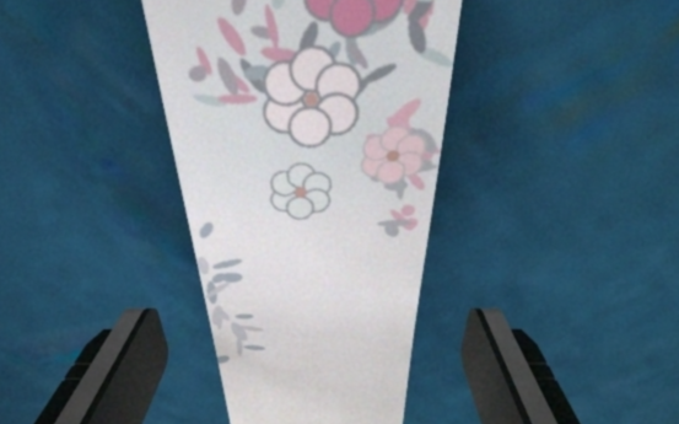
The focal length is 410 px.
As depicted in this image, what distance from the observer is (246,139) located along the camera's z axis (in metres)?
0.09

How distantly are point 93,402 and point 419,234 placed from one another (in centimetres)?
7.9

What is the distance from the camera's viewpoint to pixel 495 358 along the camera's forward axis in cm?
9.5

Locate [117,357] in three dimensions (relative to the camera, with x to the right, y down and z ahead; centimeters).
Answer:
(-5.1, 3.3, 9.4)

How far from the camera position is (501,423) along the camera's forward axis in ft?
0.30

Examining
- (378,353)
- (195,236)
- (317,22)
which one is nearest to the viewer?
(317,22)

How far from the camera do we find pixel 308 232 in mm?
99

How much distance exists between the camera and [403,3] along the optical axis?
0.243 feet

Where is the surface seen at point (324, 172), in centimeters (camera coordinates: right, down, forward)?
(-0.3, -0.9, 9.1)

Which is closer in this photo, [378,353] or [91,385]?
[91,385]

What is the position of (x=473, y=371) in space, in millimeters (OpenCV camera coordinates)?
(36, 42, 110)

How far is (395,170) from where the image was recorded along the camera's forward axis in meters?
0.09

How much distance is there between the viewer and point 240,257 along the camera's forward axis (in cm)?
10.3

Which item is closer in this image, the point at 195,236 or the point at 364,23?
the point at 364,23

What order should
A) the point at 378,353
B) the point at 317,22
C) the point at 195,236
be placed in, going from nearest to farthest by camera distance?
the point at 317,22 → the point at 195,236 → the point at 378,353

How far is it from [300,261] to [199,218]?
27mm

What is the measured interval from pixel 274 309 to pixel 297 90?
60 millimetres

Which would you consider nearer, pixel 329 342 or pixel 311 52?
pixel 311 52

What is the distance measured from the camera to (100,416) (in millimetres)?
84

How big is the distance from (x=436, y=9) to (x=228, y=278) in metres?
0.08

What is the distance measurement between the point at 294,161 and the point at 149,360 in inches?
2.60

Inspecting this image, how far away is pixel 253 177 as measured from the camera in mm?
92

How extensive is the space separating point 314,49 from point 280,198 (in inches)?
1.33
